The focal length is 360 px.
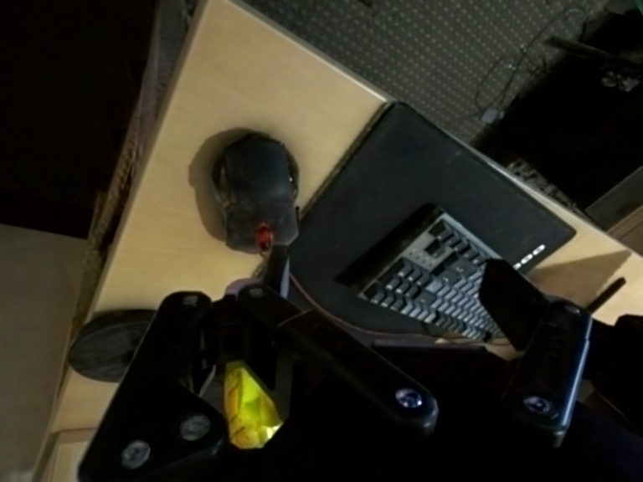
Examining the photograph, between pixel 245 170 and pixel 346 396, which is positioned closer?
pixel 346 396

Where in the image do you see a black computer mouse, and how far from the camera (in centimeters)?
[267, 203], 26.6 centimeters

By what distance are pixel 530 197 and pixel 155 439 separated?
17.83 inches

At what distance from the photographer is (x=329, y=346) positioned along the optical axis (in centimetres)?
8.3

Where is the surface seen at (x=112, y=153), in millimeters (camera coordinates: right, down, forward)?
(-603, -253, 1033)

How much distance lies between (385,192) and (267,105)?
0.142 meters

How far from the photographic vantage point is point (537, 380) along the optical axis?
0.077m

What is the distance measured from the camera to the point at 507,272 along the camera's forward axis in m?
0.140

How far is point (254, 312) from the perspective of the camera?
102 millimetres

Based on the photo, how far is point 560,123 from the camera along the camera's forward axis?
1209mm

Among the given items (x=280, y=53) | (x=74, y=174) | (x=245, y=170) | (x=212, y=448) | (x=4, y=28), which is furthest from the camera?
(x=74, y=174)

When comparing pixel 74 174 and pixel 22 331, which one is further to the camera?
pixel 74 174

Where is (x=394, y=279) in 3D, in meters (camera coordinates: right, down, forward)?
(0.080, 0.042, 0.390)

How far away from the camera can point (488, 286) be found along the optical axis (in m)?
0.153

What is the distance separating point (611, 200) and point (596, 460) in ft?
4.367

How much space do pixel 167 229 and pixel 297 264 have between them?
5.33 inches

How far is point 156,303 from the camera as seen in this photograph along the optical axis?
0.367m

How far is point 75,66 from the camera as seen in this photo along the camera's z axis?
86.0cm
